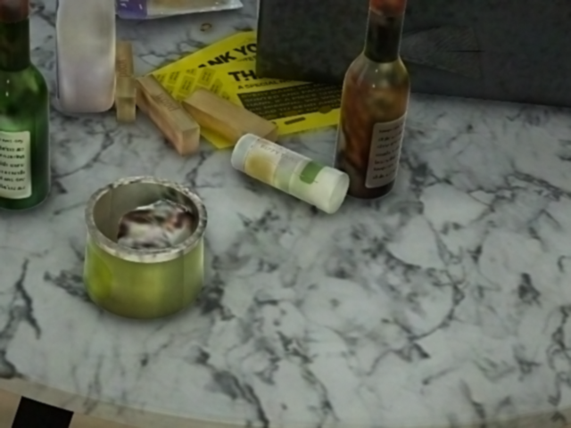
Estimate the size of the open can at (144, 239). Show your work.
Physical size ≈ 9.9 cm
Edges: (143, 319), (146, 176)
Size in the image = √((146 - 143)² + (319 - 176)²) = 143 px
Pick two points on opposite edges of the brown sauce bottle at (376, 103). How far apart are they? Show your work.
Physical size ≈ 4.8 cm
Edges: (341, 99), (407, 108)
Size in the image = √((407 - 341)² + (108 - 99)²) = 67 px
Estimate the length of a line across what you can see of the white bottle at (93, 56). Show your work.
Physical size ≈ 4.4 cm
Edges: (56, 56), (114, 56)
Size in the image = 114 - 56 = 58 px
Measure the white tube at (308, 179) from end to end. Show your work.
Physical size ≈ 7.9 cm
Edges: (249, 151), (345, 197)
Size in the image = √((345 - 249)² + (197 - 151)²) = 106 px
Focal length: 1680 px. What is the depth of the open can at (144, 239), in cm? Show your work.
Distance from the camera = focal length · physical size / size in the image = 1680 · 9.9 / 143 = 116.3 cm
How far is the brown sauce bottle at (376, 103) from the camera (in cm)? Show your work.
Distance from the camera = focal length · physical size / size in the image = 1680 · 4.8 / 67 = 120.4 cm
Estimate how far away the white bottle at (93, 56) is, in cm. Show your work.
Distance from the camera = focal length · physical size / size in the image = 1680 · 4.4 / 58 = 127.4 cm
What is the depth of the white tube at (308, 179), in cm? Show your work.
Distance from the camera = focal length · physical size / size in the image = 1680 · 7.9 / 106 = 125.2 cm
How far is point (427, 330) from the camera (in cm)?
115.7
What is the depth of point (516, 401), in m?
1.112
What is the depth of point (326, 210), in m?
1.234
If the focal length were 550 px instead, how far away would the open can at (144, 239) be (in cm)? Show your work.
Distance from the camera = focal length · physical size / size in the image = 550 · 9.9 / 143 = 38.1 cm
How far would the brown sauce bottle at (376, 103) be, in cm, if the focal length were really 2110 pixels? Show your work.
Distance from the camera = focal length · physical size / size in the image = 2110 · 4.8 / 67 = 151.2 cm
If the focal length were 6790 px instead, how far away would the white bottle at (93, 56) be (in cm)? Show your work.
Distance from the camera = focal length · physical size / size in the image = 6790 · 4.4 / 58 = 515.1 cm
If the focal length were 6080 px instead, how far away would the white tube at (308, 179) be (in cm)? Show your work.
Distance from the camera = focal length · physical size / size in the image = 6080 · 7.9 / 106 = 453.1 cm
